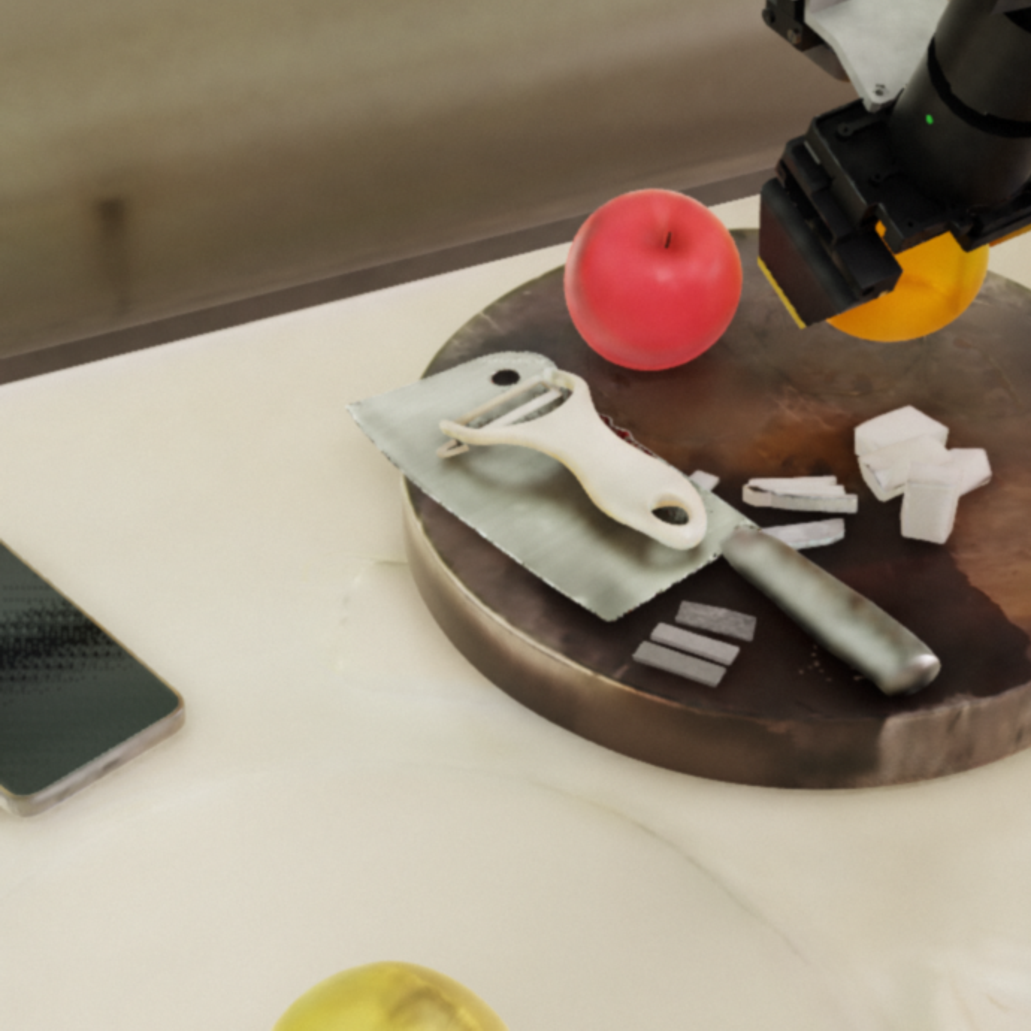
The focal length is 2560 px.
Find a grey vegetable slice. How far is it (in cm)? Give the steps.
Position in the image: (679, 635)
Endpoints: (654, 630), (736, 657)
Size in pixels = √((736 - 654)² + (657 - 630)²) = 86 px
Physical size ≈ 3.3 cm
Distance from the camera = focal length × physical size / size in pixels = 2560 × 3.3 / 86 = 98.2 cm
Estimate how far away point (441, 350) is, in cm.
109.2
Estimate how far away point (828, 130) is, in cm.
96.1
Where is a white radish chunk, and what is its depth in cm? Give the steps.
Position in the image: (924, 481)
Endpoints: (904, 497), (956, 507)
Size in pixels = √((956 - 904)² + (507 - 497)²) = 53 px
Physical size ≈ 2.1 cm
Distance from the camera = focal length × physical size / size in pixels = 2560 × 2.1 / 53 = 101.4 cm
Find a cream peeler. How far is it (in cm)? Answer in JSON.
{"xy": [581, 438], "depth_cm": 100.9}
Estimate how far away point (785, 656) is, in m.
0.945
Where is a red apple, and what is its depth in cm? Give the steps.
Position in the image: (658, 305)
Endpoints: (653, 190), (653, 370)
Size in pixels = 370 - 190 = 180 px
Physical size ≈ 7.4 cm
Distance from the camera = focal length × physical size / size in pixels = 2560 × 7.4 / 180 = 105.2 cm
